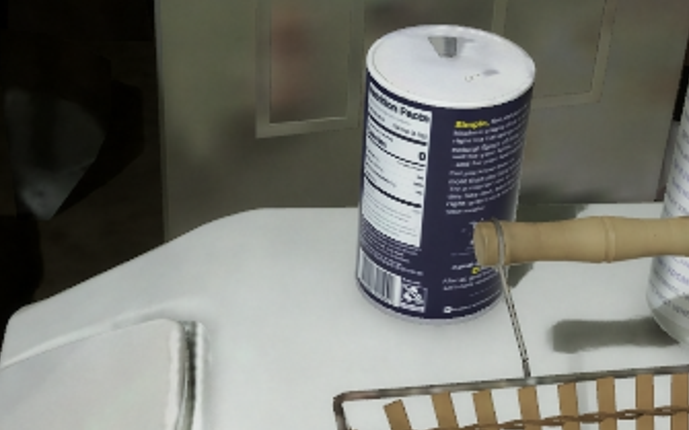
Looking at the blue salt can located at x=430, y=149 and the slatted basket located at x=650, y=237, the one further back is the blue salt can.
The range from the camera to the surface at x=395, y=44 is 68.0 centimetres.
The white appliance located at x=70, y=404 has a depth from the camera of 71.7 centimetres.
